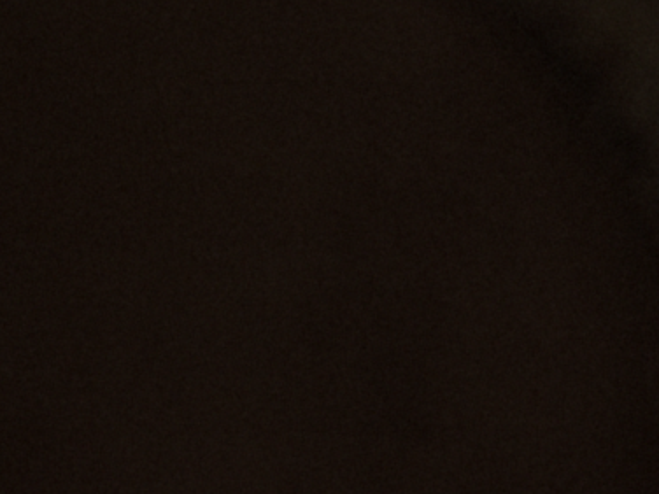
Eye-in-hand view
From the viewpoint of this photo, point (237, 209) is 183 millimetres away.
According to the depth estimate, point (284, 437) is 171 millimetres from the camera.
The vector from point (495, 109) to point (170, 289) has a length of 68 millimetres.
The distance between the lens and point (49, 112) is 190 millimetres.
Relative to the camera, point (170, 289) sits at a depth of 180 millimetres.
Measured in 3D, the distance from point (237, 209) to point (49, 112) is 39 millimetres.
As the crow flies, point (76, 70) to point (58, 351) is 52 millimetres.
